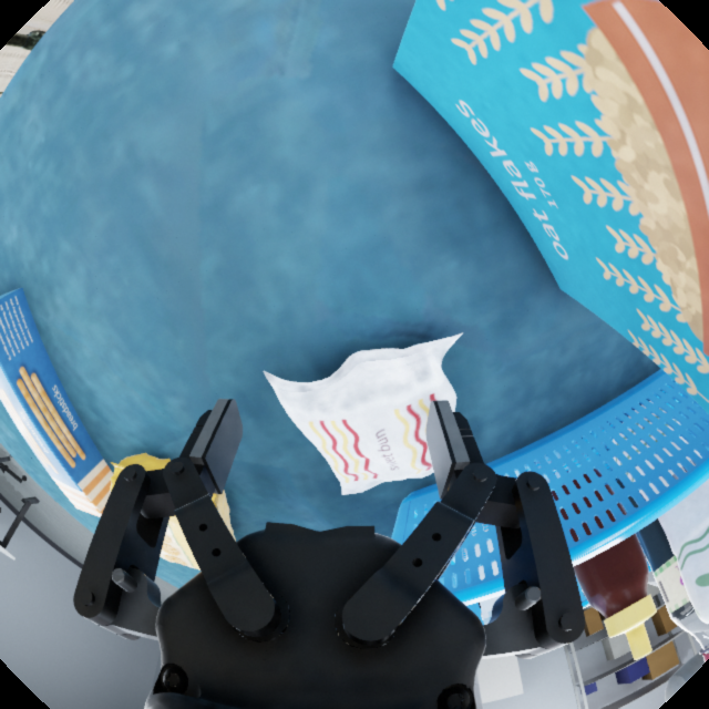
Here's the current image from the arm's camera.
Estimate the true distance between point 340,585 and the blue basket near 569,458.
Answer: Approximately 17.7cm.
does the white snack bag near 368,404 exceed 30cm in distance from the camera
Answer: No.
Tell me the distance from the viewpoint to the blue basket near 569,458.
Answer: Approximately 16.9cm.
Find the depth of point 434,459.
Answer: Approximately 12.4cm.
Depth to point 372,423, please.
Answer: Approximately 15.3cm.
